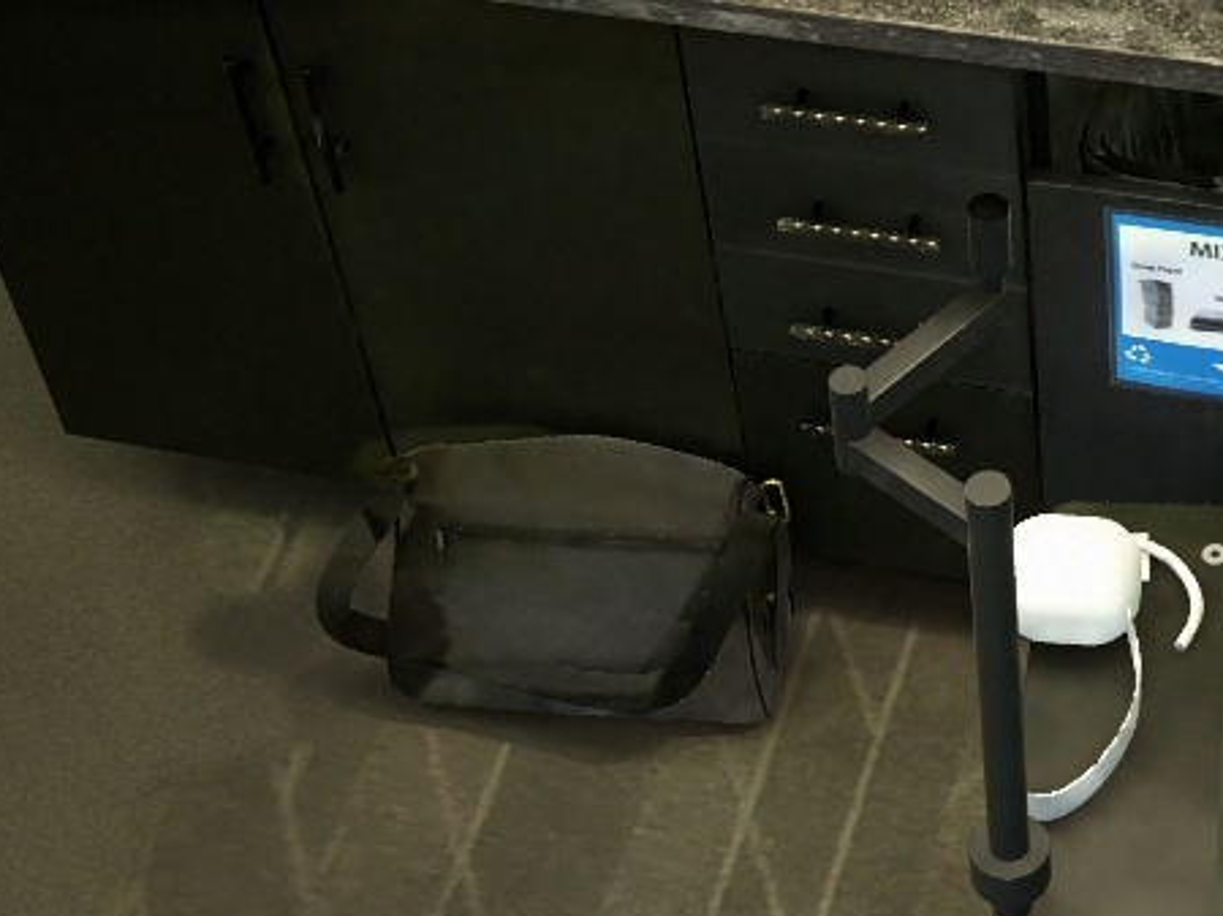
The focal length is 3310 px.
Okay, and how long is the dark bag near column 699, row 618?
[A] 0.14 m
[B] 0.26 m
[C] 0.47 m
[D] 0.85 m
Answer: [C] 0.47 m
